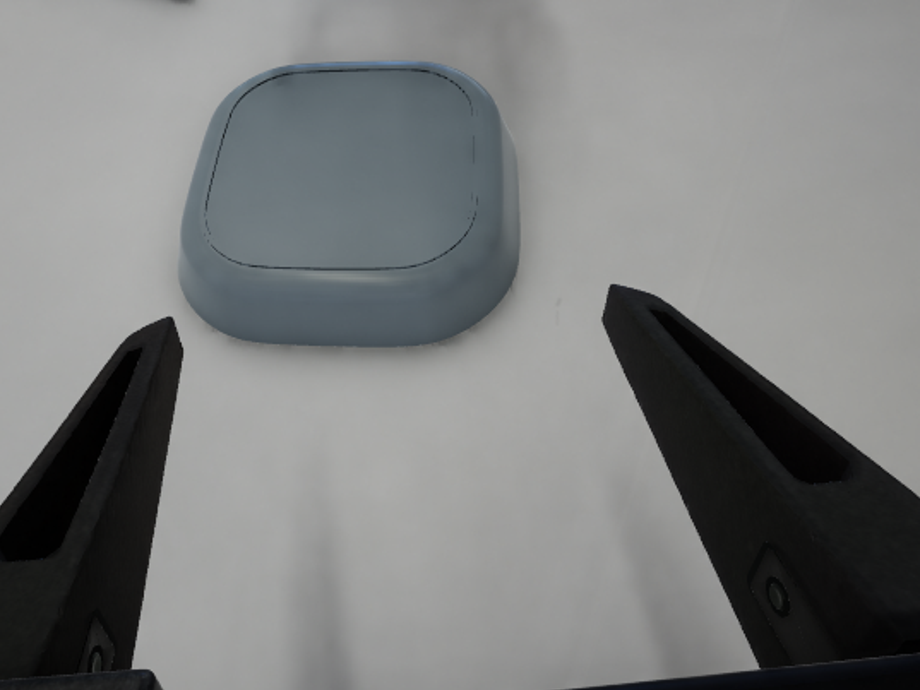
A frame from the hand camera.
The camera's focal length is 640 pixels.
Prompt: Work out how far the gripper fingertips are from pixel x=657, y=107. [m] Format: JSON
Response: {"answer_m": 0.206}

Prompt: what's the forward distance to the grey blue tray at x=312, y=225 from the fingertips along the gripper's axis
[m] Format: JSON
Response: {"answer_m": 0.102}

Prompt: Align with pixel x=531, y=12: left or right? Format: JSON
Response: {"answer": "right"}

Prompt: Along the gripper's pointing direction, would pixel x=531, y=12 lie beyond a 0.4 m advance? Format: JSON
Response: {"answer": false}

